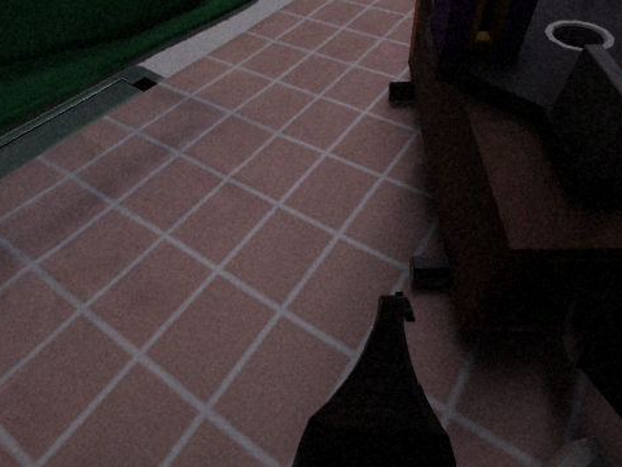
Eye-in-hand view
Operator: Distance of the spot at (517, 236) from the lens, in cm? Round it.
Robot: ~10 centimetres
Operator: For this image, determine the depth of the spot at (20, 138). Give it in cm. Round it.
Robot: ~26 centimetres
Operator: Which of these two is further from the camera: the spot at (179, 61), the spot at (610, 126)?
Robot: The spot at (179, 61)
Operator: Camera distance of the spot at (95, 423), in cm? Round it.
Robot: ~15 centimetres
